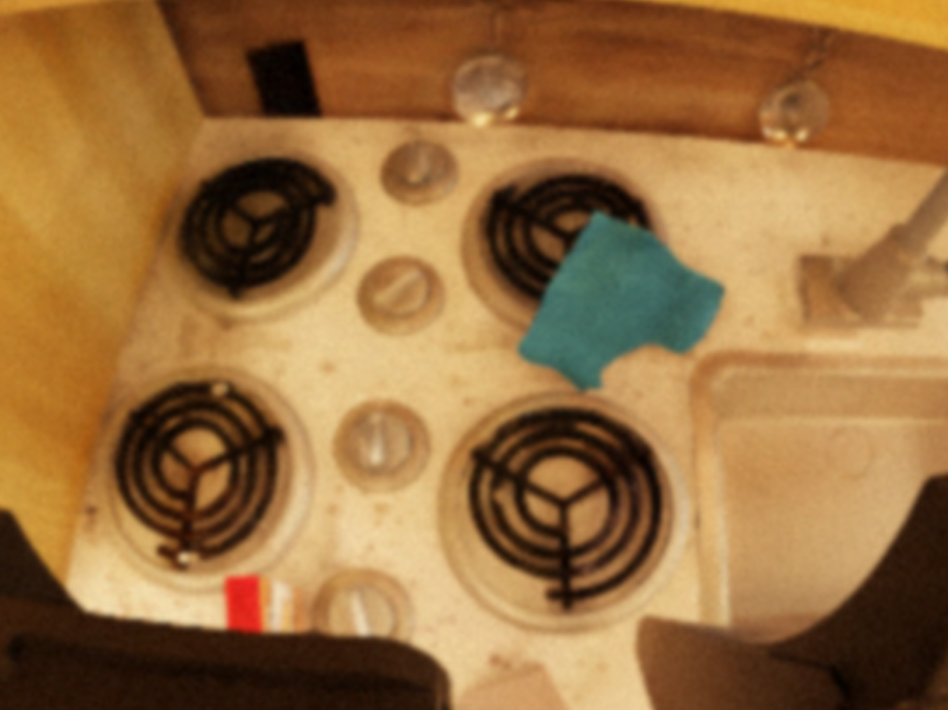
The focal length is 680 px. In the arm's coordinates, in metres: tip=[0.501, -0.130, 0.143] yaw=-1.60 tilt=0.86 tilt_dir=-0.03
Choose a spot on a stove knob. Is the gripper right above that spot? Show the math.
Stove knob: at (386, 435)
Going straight down, the gripper lands at: (485, 642)
Error right in the image ≈ -0.047 m
Error up in the image ≈ 0.112 m
Image right, in the arm's axes = (cos(yaw), sin(yaw)) = (cos(-1.60), sin(-1.60)) = (-0.029, -1.000)
Image up, in the arm's axes = (-sin(yaw), cos(yaw)) = (1.000, -0.029)
Move = error right × image right + error up × image up = -0.047 × (-0.029, -1.000) + 0.112 × (1.000, -0.029) = (0.113, 0.044) m
Target = tip + move = (0.501, -0.130) + (0.113, 0.044) = (0.614, -0.086) m
Distance to move = √(0.113² + 0.044²) = 0.121 m
Lined up (within 0.02 m)? 0.121 ≥ 0.02, so no
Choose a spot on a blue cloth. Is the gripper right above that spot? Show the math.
Blue cloth: at (599, 281)
Going straight down, the gripper lands at: (485, 642)
Error right in the image ≈ 0.074 m
Error up in the image ≈ 0.191 m
Image right, in the arm's axes = (cos(yaw), sin(yaw)) = (cos(-1.60), sin(-1.60)) = (-0.029, -1.000)
Image up, in the arm's axes = (-sin(yaw), cos(yaw)) = (1.000, -0.029)
Move = error right × image right + error up × image up = 0.074 × (-0.029, -1.000) + 0.191 × (1.000, -0.029) = (0.189, -0.080) m
Target = tip + move = (0.501, -0.130) + (0.189, -0.080) = (0.690, -0.210) m
Distance to move = √(0.189² + (-0.080)²) = 0.205 m
Lined up (within 0.02 m)? 0.205 ≥ 0.02, so no
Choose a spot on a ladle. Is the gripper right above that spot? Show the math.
Ladle: at (806, 110)
Going straight down, the gripper lands at: (485, 642)
Error right in the image ≈ 0.238 m
Error up in the image ≈ 0.310 m
Image right, in the arm's axes = (cos(yaw), sin(yaw)) = (cos(-1.60), sin(-1.60)) = (-0.029, -1.000)
Image up, in the arm's axes = (-sin(yaw), cos(yaw)) = (1.000, -0.029)
Move = error right × image right + error up × image up = 0.238 × (-0.029, -1.000) + 0.310 × (1.000, -0.029) = (0.303, -0.247) m
Target = tip + move = (0.501, -0.130) + (0.303, -0.247) = (0.804, -0.377) m
Distance to move = √(0.303² + (-0.247)²) = 0.391 m
Lined up (within 0.02 m)? 0.391 ≥ 0.02, so no
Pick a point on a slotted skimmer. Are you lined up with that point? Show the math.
Slotted skimmer: at (512, 92)
Going straight down, the gripper lands at: (485, 642)
Error right in the image ≈ 0.033 m
Error up in the image ≈ 0.331 m
Image right, in the arm's axes = (cos(yaw), sin(yaw)) = (cos(-1.60), sin(-1.60)) = (-0.029, -1.000)
Image up, in the arm's axes = (-sin(yaw), cos(yaw)) = (1.000, -0.029)
Move = error right × image right + error up × image up = 0.033 × (-0.029, -1.000) + 0.331 × (1.000, -0.029) = (0.330, -0.043) m
Target = tip + move = (0.501, -0.130) + (0.330, -0.043) = (0.831, -0.173) m
Distance to move = √(0.330² + (-0.043)²) = 0.333 m
Lined up (within 0.02 m)? 0.333 ≥ 0.02, so no
